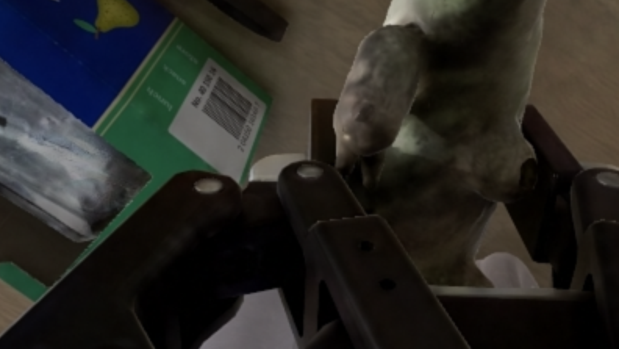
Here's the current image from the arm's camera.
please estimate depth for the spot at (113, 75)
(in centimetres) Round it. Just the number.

26

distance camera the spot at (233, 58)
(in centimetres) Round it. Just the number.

33

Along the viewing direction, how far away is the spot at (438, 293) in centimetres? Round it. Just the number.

10

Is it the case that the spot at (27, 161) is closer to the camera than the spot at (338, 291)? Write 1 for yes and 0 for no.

0

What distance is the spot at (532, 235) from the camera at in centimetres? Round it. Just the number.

14

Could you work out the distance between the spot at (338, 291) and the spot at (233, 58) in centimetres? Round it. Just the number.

25

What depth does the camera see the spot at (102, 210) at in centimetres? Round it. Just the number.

30

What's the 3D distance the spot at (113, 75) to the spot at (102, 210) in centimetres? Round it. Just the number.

7

